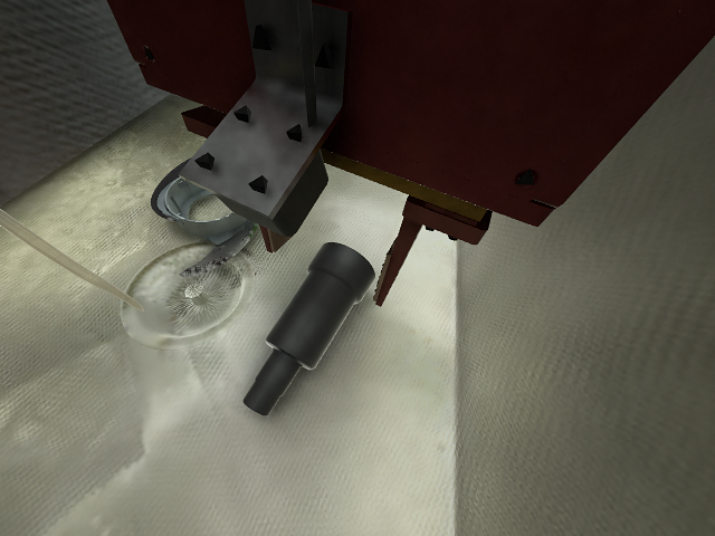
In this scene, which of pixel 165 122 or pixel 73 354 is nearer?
pixel 73 354

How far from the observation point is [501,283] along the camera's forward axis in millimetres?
161

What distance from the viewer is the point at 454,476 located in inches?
5.99

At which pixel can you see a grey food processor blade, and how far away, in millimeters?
(174, 192), 211 millimeters

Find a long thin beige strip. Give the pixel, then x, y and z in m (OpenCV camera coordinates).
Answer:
[43, 249], at (-0.140, -0.008, 0.111)

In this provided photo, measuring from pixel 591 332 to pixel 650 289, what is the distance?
0.078 ft

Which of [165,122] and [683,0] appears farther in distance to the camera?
[165,122]

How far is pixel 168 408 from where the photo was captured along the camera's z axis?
0.15 metres

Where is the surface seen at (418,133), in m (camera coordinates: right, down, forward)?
(0.015, -0.033, 0.061)

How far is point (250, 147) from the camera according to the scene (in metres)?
0.06

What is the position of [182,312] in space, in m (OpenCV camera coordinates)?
(-0.138, 0.035, 0.197)

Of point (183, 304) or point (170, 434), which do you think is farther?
point (183, 304)

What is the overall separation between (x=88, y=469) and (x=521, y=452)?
0.22 m

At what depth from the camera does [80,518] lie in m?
0.12

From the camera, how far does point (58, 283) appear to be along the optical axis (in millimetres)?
178

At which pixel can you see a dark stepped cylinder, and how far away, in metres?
[341,285], 0.166 metres

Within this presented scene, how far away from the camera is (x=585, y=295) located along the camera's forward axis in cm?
10.3

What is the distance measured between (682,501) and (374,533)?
0.433ft

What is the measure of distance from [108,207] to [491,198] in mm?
296

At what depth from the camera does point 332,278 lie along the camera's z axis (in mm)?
165
